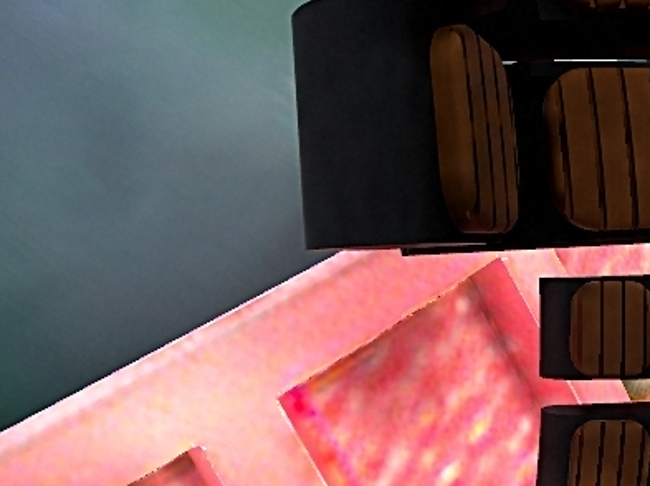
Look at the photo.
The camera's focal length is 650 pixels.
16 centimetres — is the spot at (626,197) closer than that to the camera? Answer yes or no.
yes
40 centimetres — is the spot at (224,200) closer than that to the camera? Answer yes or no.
yes
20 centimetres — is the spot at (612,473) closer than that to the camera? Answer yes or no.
yes
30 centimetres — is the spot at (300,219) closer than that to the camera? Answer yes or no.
yes
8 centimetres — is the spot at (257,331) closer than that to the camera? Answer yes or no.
no
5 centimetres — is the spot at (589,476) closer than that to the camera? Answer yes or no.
no
